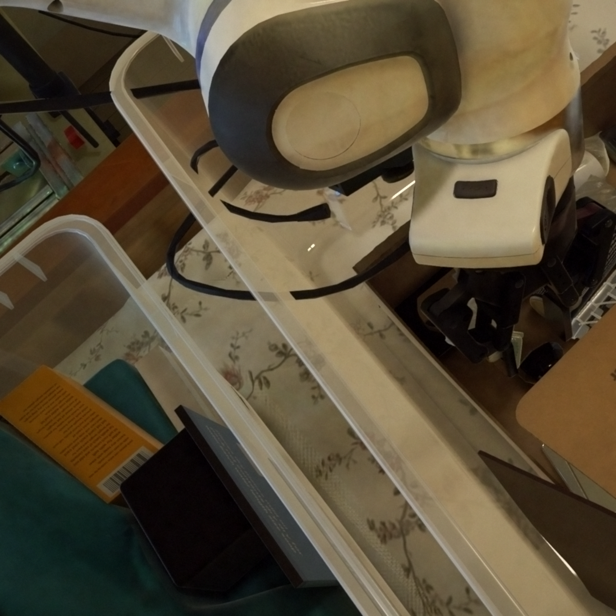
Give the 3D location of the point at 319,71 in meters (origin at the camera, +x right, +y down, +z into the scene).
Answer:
(0.004, -0.093, 0.278)

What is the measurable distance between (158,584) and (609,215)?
0.35 m

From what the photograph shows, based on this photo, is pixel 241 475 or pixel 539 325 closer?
pixel 241 475

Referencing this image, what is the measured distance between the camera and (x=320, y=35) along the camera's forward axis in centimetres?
27.8

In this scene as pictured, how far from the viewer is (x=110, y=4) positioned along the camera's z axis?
1.197ft

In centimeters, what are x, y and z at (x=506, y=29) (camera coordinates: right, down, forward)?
(8.4, -11.7, 29.6)

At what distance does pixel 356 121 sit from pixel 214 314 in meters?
0.40

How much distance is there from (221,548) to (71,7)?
289mm

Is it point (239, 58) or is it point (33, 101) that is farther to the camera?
point (33, 101)

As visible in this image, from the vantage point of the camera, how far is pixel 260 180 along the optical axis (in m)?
0.33

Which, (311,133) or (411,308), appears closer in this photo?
(311,133)

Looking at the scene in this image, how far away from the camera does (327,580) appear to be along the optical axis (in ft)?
1.17

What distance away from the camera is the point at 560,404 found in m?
0.34

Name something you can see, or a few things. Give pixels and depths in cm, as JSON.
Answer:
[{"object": "orange carton", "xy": [52, 417], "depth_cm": 45.4}]

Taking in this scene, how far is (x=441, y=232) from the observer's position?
0.34 m

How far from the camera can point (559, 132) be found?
0.34 m

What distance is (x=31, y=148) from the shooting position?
67.1 centimetres

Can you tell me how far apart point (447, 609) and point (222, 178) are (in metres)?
0.34
